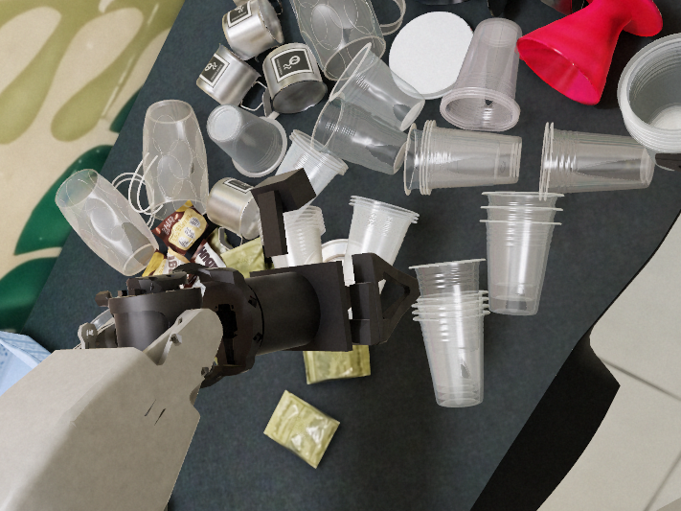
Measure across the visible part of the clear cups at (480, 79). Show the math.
Physical size ≈ 9.9 cm
Opposite edges: (479, 130), (482, 21)
Size in the image = sqrt((482 - 479)^2 + (130 - 21)^2) = 109 px
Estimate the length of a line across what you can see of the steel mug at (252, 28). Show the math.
Physical size ≈ 5.3 cm
Opposite edges: (239, 6), (266, 49)
Size in the image = sqrt((266 - 239)^2 + (49 - 6)^2) = 51 px
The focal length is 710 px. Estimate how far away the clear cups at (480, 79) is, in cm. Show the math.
Distance from the camera = focal length * physical size / size in the image = 710 * 9.9 / 109 = 64.5 cm
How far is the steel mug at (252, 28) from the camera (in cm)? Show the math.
Distance from the camera = focal length * physical size / size in the image = 710 * 5.3 / 51 = 73.8 cm
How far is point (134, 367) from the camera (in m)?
0.398
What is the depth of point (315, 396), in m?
0.729
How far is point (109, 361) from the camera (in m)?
0.398
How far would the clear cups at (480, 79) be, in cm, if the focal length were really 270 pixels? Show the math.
Distance from the camera = focal length * physical size / size in the image = 270 * 9.9 / 109 = 24.5 cm
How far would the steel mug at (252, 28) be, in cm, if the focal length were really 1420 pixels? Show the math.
Distance from the camera = focal length * physical size / size in the image = 1420 * 5.3 / 51 = 147.6 cm
